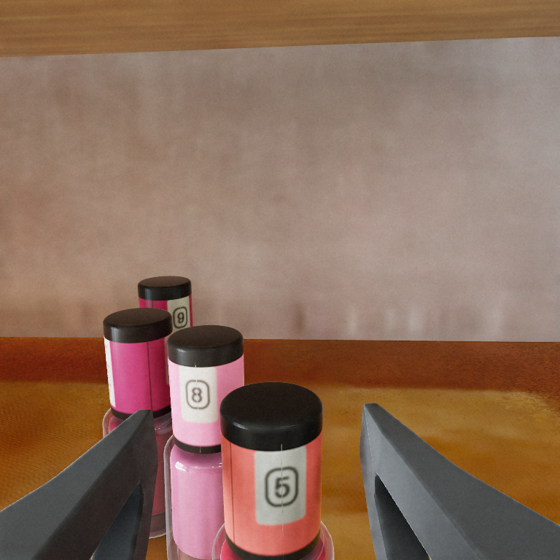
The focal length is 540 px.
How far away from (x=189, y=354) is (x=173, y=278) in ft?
0.282

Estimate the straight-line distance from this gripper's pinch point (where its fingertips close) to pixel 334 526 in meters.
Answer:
0.091

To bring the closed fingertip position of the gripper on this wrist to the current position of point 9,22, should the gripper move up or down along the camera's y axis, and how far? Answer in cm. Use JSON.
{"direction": "up", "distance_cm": 16.4}

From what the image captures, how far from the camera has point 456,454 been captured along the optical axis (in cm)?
22.9

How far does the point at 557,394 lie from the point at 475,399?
46 mm

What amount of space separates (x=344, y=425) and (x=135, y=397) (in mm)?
117

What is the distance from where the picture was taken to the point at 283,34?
0.320 metres

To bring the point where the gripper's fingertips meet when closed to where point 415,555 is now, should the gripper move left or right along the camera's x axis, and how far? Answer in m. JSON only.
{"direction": "right", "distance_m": 0.029}

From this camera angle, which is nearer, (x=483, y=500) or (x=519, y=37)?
(x=483, y=500)

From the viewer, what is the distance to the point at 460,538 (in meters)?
0.063

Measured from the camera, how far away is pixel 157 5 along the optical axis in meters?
0.251

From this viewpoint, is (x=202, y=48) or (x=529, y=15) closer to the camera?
(x=529, y=15)

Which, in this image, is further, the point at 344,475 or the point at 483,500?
the point at 344,475

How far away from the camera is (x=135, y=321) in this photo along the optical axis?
0.559ft

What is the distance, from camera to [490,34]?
33.4cm

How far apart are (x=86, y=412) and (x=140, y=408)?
0.370ft

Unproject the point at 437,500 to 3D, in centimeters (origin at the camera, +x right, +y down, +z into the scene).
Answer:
(2.1, 2.9, 7.0)

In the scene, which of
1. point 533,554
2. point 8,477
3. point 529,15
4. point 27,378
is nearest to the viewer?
point 533,554

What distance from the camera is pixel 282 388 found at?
0.121 meters

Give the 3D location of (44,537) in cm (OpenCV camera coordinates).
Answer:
(-2.7, 3.0, 6.3)

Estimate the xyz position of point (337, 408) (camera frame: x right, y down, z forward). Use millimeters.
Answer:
(29, 65, 271)

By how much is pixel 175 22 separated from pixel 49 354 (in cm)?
21.5

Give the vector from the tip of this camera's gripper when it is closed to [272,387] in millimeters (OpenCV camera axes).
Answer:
(3, -8, 6)

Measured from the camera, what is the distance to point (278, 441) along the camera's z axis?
4.14 inches

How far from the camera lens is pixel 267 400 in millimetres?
115

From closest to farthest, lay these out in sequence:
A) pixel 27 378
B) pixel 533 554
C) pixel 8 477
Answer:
1. pixel 533 554
2. pixel 8 477
3. pixel 27 378

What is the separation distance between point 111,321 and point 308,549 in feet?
0.306
